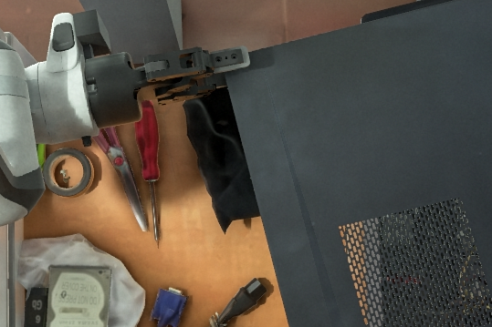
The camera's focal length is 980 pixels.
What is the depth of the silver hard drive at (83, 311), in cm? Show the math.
Actual size ≈ 7.1 cm
Opposite edges: (47, 309), (108, 313)
Size in the image = √((108 − 47)² + (313 − 309)²) = 61 px
Depth = focal length × actual size ÷ size in the image = 980 × 7.1 ÷ 61 = 114.1 cm
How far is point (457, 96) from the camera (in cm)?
100.9
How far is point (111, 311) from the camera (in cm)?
114.9
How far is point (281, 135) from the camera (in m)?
1.016
